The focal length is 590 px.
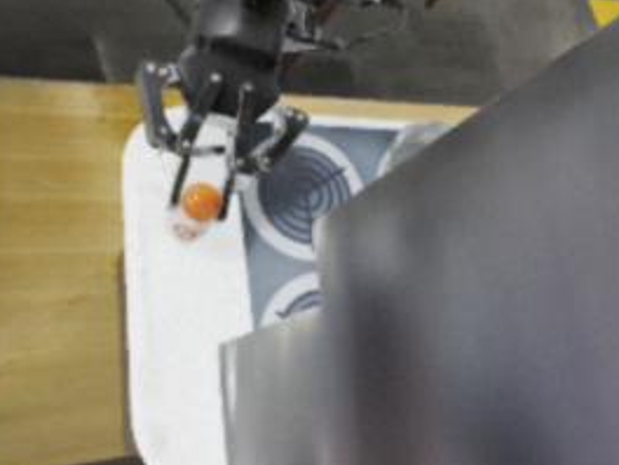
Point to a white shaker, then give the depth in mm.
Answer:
(195, 198), 396 mm

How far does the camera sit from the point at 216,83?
0.419m

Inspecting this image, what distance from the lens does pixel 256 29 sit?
416 millimetres

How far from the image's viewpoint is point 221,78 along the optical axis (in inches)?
16.56

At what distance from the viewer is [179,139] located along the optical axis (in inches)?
15.97

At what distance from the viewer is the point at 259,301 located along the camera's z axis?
1.528ft

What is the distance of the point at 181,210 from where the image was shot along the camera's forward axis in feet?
1.327

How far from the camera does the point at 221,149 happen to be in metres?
0.482

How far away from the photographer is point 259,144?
0.504m
